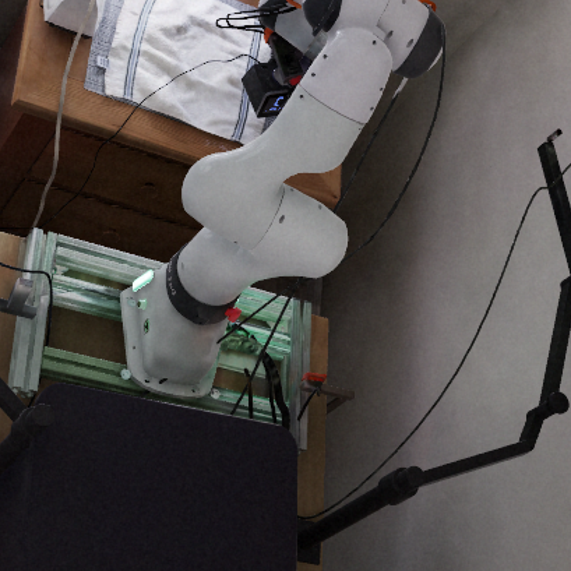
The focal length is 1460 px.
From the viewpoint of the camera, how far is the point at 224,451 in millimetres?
2064

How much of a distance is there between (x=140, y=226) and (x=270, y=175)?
100.5 cm

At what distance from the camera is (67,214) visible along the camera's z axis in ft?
9.75

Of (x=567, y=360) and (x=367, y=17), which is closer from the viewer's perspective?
(x=367, y=17)

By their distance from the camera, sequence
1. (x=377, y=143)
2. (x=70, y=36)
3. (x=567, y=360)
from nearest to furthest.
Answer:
(x=567, y=360) < (x=70, y=36) < (x=377, y=143)

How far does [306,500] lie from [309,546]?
0.301ft

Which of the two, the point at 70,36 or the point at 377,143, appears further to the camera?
the point at 377,143

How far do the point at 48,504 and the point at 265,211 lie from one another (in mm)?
500

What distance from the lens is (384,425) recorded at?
2984 mm

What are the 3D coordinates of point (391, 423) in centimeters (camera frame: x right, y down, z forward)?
(21.5, 28.0, 295.8)

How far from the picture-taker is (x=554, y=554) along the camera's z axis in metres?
2.33

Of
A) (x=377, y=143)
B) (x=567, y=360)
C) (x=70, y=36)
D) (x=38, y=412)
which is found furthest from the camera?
(x=377, y=143)

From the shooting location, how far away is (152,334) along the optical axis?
2273mm

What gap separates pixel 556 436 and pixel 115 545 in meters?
0.83

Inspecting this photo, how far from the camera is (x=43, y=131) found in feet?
8.93

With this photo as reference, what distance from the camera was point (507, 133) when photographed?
2.85m

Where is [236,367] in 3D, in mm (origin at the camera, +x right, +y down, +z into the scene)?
(-81, 137, 2443)

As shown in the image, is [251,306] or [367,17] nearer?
[367,17]

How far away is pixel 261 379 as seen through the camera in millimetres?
2458

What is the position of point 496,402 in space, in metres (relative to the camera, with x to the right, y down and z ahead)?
(0.378, 0.211, 2.614)

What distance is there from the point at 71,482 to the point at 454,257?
119.2 centimetres

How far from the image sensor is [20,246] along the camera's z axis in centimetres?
234.7
